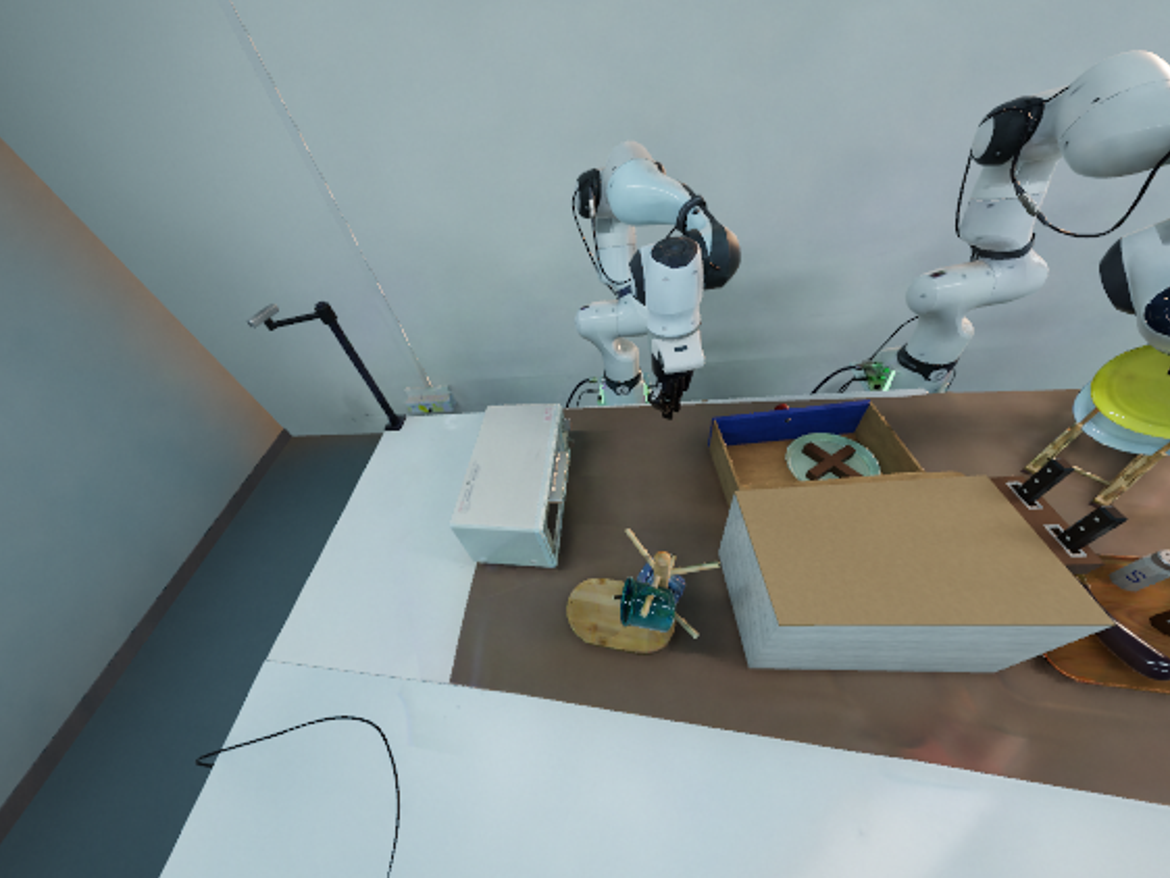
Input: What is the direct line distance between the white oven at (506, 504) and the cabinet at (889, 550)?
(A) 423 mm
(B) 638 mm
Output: B
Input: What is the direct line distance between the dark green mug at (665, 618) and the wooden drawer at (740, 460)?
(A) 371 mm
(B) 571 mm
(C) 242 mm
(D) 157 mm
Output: B
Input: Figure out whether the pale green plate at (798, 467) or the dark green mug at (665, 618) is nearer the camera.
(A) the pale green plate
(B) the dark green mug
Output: B
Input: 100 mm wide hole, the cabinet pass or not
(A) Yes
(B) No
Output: B
